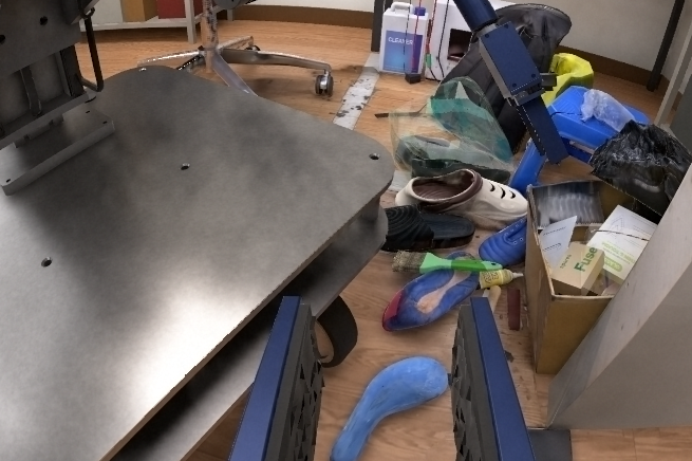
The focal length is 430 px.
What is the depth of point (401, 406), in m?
0.58
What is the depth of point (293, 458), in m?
0.06
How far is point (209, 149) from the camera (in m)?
0.44
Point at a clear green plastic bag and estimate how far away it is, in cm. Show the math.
Location: (464, 127)
Edge pixels: (398, 168), (499, 123)
Apparent size = sqrt((499 - 398)^2 + (168 - 123)^2) = 111 px
True size ≈ 27.5 cm
Depth = focal length * true size / apparent size = 430 * 27.5 / 111 = 106.5 cm
